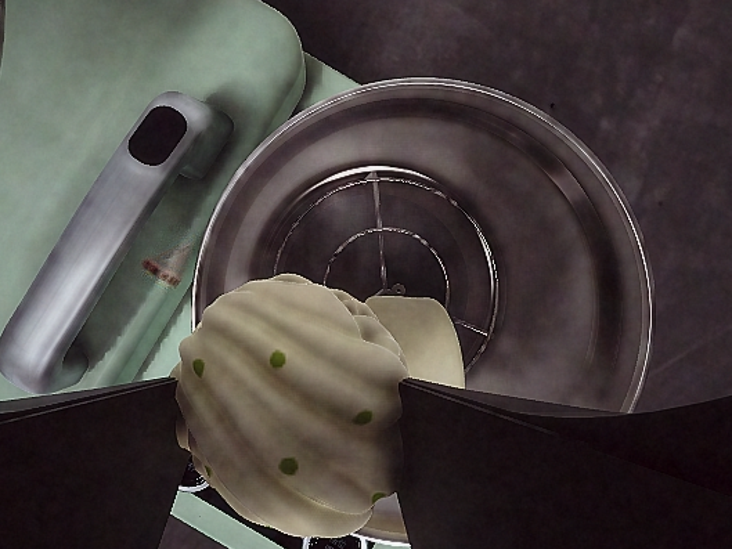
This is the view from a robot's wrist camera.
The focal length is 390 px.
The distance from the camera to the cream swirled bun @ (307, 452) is 2.9 in.
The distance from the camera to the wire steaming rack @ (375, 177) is 7.3 in.
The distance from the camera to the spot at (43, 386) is 5.3 in.
